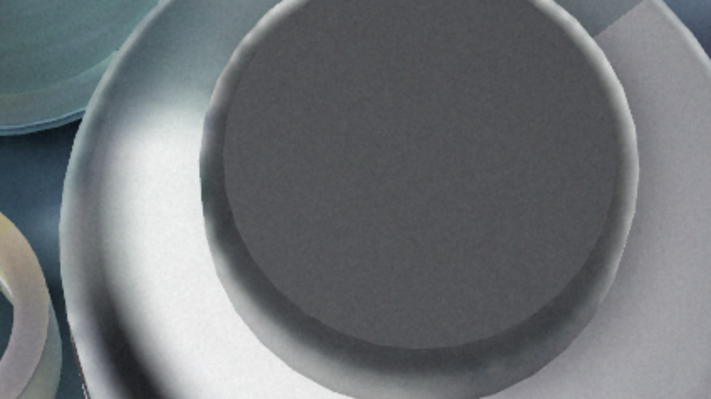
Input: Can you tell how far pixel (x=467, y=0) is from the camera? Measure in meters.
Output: 0.648 m.
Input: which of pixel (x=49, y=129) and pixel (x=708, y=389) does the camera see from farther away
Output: Pixel (x=49, y=129).
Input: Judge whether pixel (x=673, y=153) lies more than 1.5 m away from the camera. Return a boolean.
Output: False
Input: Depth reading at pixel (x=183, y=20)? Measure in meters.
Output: 0.684 m.
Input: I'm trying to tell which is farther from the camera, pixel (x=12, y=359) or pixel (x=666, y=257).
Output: Pixel (x=12, y=359).
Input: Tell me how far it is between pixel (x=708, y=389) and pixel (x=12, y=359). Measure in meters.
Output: 0.189 m.
